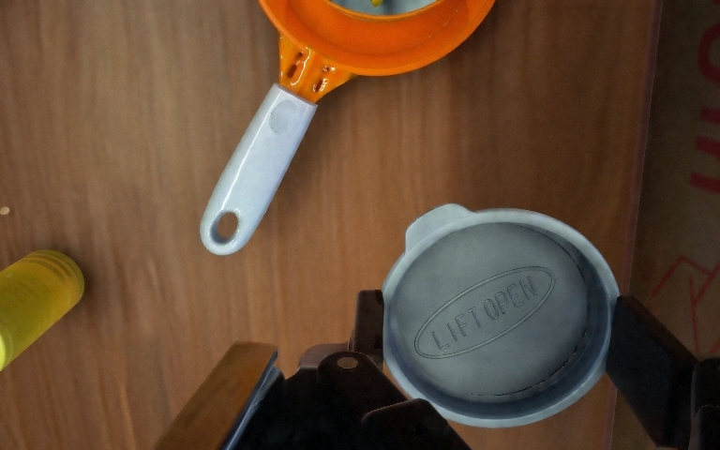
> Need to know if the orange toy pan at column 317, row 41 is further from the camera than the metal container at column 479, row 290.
yes
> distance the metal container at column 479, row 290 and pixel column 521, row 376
roughly 3.1 cm
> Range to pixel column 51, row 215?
roughly 24.9 cm
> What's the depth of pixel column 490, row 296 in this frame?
roughly 16.5 cm
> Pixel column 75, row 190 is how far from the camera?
roughly 24.6 cm
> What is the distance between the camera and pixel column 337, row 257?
roughly 25.4 cm
